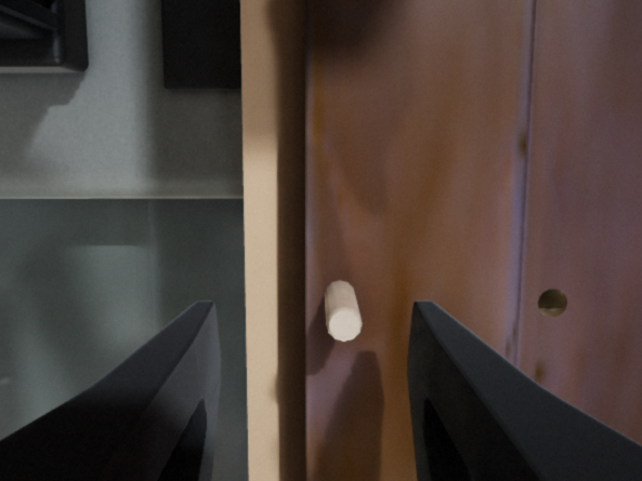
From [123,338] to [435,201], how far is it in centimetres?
100.3

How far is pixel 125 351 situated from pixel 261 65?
0.988 meters

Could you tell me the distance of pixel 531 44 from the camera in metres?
0.112

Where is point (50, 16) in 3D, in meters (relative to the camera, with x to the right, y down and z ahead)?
(-0.283, -0.234, 0.667)

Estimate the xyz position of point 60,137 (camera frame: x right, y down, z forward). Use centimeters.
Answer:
(-32.6, -12.9, 79.9)

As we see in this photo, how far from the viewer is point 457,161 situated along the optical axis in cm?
11.5

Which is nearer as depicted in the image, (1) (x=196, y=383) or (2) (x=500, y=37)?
(1) (x=196, y=383)

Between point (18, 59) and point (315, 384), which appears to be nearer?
point (315, 384)

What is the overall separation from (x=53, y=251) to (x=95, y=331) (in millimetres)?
146

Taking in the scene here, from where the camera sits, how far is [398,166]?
115 millimetres

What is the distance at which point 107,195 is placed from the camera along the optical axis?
830mm

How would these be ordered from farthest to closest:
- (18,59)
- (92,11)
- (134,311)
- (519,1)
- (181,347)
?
1. (134,311)
2. (92,11)
3. (18,59)
4. (519,1)
5. (181,347)

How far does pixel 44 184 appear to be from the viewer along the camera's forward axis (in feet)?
2.668

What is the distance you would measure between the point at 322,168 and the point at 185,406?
0.054 m

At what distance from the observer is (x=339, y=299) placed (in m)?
0.105

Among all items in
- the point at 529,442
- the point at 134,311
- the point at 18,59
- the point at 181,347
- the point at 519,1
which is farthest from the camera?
the point at 134,311

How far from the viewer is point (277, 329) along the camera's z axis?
144mm

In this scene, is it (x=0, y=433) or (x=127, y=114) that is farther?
(x=0, y=433)

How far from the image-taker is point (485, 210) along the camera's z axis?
0.383ft

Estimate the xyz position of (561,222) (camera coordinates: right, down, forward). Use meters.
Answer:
(0.044, -0.003, 0.117)

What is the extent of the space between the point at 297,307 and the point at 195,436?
0.059m

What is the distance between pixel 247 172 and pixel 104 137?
2.355 ft

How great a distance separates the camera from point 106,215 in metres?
1.011
